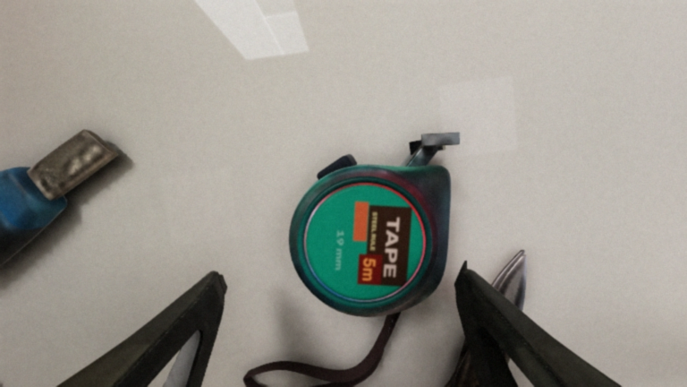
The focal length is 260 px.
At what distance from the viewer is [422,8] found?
0.432ft

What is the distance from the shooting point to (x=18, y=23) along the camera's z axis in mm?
135

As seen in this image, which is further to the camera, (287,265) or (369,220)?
(287,265)

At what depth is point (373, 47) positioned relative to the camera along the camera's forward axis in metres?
0.134

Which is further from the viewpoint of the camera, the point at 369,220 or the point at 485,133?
the point at 485,133

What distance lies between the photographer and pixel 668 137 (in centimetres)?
13.6

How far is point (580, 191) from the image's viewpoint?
0.139 metres

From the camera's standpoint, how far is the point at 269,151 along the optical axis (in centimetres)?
13.9

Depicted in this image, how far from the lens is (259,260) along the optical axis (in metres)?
0.144

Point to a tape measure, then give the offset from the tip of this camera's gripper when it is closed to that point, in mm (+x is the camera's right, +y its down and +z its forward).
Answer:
[353,225], offset (5, -23, -5)

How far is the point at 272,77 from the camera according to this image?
0.135 m

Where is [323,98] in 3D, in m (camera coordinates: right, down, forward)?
(-0.011, -0.050, 0.136)

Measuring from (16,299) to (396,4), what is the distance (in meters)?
0.268

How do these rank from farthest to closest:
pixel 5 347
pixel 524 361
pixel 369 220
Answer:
1. pixel 5 347
2. pixel 369 220
3. pixel 524 361

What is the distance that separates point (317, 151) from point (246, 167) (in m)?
0.040

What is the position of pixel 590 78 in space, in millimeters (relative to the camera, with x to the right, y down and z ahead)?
(129, -60, 134)

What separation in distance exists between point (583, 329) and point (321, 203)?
6.64 inches

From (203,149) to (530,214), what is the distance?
18.1 centimetres
